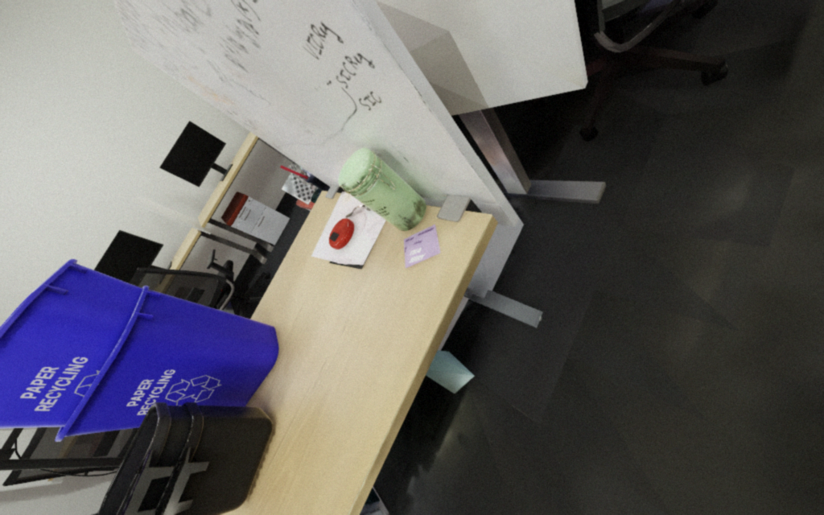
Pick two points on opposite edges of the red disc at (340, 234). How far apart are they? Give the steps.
True size ≈ 9.0 cm
Edges: (334, 248), (349, 218)
Size in the image = √((349 − 334)² + (248 − 218)²) = 34 px
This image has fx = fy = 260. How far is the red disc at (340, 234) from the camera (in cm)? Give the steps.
Distance from the camera = focal length × true size ÷ size in the image = 260 × 9.0 ÷ 34 = 68.8 cm
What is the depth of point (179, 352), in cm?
52.9
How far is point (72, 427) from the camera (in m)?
0.478
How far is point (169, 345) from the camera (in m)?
0.517
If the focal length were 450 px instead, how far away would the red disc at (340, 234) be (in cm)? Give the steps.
Distance from the camera = focal length × true size ÷ size in the image = 450 × 9.0 ÷ 34 = 119.1 cm
